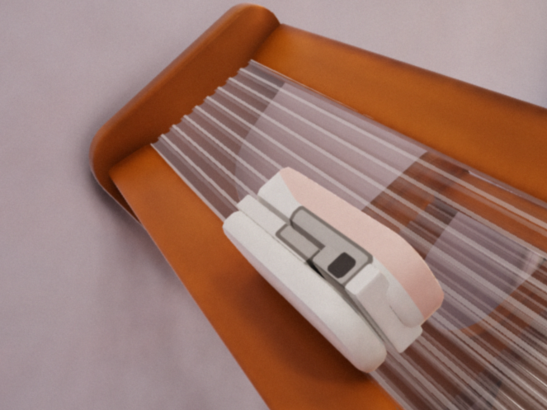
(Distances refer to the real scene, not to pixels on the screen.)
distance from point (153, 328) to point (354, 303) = 210mm
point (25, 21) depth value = 297mm
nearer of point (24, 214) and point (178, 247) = point (178, 247)
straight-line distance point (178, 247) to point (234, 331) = 53mm
